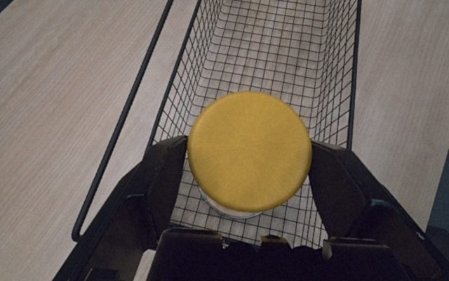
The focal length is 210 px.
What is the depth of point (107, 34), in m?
0.281
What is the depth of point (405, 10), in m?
0.279
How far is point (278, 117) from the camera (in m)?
0.099
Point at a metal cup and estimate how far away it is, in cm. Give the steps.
Position in the image: (236, 167)
Edges: (223, 95), (275, 207)
Size in the image = √((275 − 223)² + (207 − 95)²) = 123 px
Actual size ≈ 5.8 cm
Distance from the camera = focal length × actual size ÷ size in the image = 210 × 5.8 ÷ 123 = 9.9 cm
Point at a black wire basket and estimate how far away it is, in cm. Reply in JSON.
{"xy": [190, 27], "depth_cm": 18.9}
